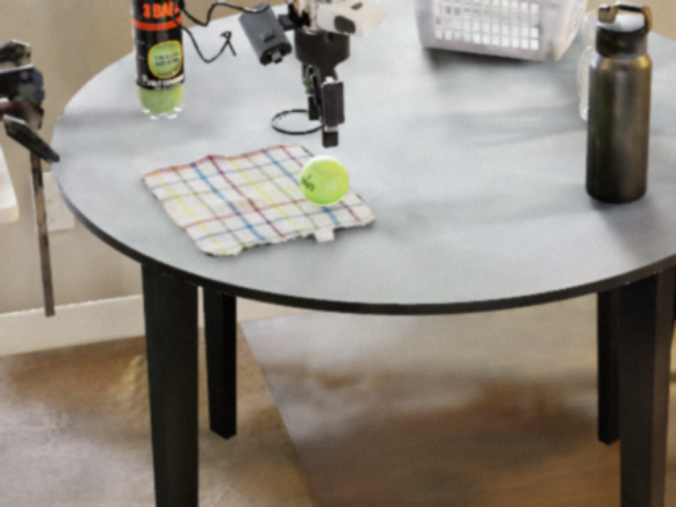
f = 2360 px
Say the depth of the checkered cloth at pixel (264,211).
=> 3.26 metres
Camera-to-tennis ball at pixel (329,186) range?
=> 3.24 metres
Where along the depth axis is the dark gray water bottle at pixel (609,89), counting from the camera?
=> 3.19 metres
From this vantage point, how far off is the spot at pixel (168,123)?
=> 3.54 metres
Distance from the spot at pixel (8,440) to the checkered cloth at pixel (264,211)?
=> 1.10 metres
In terms of distance to the camera, which is greater: the spot at pixel (276,395) or the spot at pixel (367,12)?
=> The spot at pixel (276,395)
